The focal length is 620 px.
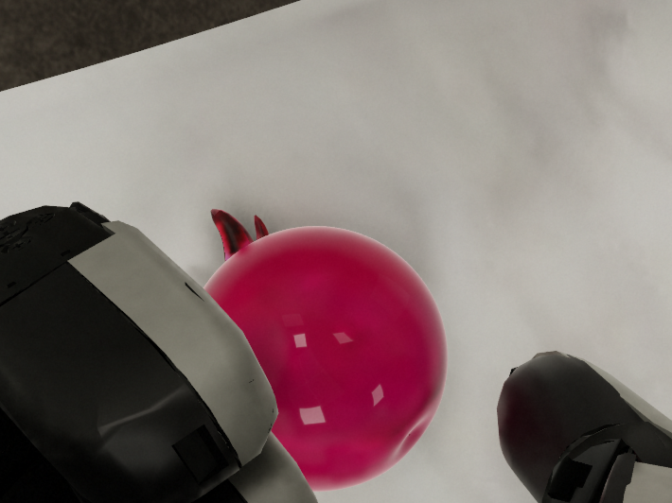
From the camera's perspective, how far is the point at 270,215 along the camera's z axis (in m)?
0.215

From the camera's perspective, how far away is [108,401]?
0.148ft

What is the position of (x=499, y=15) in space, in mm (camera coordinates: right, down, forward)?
(53, -76, 204)

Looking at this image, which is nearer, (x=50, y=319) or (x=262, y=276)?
(x=50, y=319)

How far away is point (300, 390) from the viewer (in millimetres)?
146

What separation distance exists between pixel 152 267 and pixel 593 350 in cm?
20.9

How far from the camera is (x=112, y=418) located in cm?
4.4

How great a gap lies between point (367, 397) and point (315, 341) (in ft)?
0.062

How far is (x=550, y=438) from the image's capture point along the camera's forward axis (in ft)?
0.402

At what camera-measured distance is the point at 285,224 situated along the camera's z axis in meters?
0.216

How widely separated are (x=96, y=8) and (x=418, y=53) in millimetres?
813

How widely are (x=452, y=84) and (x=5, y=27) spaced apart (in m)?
0.878

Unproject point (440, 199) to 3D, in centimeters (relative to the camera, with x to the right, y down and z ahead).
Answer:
(3.6, -1.8, 21.5)

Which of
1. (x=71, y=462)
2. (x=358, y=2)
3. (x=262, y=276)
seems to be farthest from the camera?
(x=358, y=2)

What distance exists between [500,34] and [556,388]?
0.125 meters

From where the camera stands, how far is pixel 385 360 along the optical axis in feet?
0.495

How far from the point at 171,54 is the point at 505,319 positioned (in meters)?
0.147

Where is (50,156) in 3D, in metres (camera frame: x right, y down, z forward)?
(-0.096, -0.032, 0.209)

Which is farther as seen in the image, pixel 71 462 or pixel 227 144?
pixel 227 144

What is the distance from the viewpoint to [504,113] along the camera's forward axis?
8.27 inches

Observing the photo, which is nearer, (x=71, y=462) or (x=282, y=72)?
(x=71, y=462)

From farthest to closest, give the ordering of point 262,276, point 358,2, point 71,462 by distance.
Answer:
point 358,2 > point 262,276 > point 71,462

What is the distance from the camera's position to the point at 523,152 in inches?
8.38
